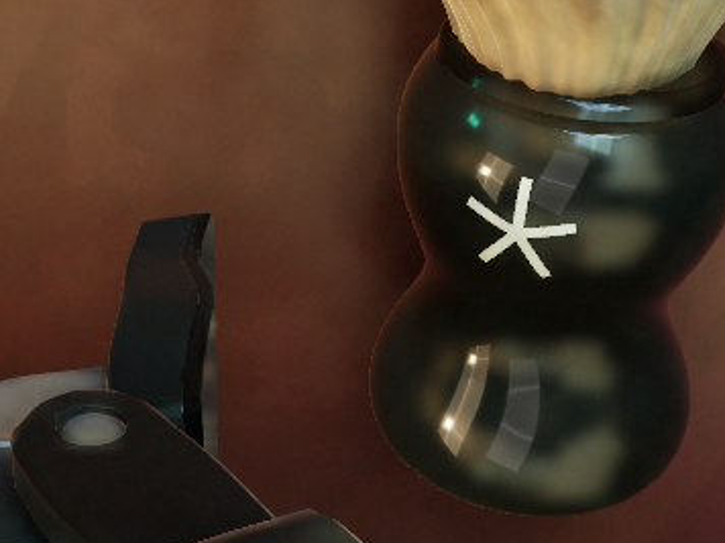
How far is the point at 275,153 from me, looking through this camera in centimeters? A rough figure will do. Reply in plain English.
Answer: About 20 cm from the camera.
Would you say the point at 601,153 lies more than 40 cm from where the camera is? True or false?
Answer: False
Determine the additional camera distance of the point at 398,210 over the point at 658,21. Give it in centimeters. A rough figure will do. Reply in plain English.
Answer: The point at 398,210 is farther by 5 cm.
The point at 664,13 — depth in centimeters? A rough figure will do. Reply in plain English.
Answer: About 15 cm from the camera.
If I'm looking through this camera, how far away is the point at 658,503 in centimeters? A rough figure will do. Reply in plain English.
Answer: It's 23 cm away.
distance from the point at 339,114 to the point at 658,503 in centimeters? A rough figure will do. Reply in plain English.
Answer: About 7 cm.
